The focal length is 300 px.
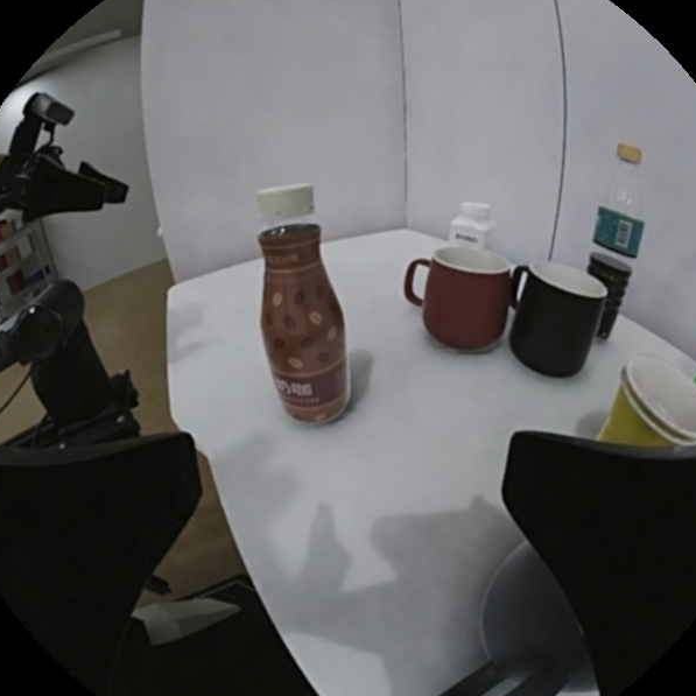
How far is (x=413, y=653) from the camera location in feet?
0.286

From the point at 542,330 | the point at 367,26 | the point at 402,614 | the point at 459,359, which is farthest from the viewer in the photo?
the point at 367,26

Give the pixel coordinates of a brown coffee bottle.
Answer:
(289, 301)

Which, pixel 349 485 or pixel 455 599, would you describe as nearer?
pixel 455 599

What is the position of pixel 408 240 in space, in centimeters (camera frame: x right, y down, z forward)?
(13.7, -24.5, 64.0)

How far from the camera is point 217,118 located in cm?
40.2

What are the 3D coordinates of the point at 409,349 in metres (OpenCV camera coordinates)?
(0.062, 0.001, 0.295)

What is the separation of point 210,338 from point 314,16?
2.273ft

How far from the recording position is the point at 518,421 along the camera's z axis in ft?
0.674

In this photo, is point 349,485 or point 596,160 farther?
point 596,160

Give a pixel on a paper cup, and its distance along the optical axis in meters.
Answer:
[688,413], 0.095 meters

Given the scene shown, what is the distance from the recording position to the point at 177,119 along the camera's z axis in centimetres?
36.5

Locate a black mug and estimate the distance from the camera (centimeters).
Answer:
[575,311], 20.0 centimeters

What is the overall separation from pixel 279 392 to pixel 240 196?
0.477 metres

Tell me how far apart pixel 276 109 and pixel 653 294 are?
739 millimetres

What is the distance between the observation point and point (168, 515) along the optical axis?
56mm

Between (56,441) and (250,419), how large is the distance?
0.349 metres

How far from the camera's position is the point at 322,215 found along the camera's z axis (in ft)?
2.030

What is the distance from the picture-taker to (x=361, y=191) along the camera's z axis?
63.6cm

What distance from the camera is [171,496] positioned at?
2.31 inches

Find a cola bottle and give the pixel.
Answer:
[611,222]

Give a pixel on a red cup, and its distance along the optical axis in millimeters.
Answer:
(464, 313), 250 millimeters
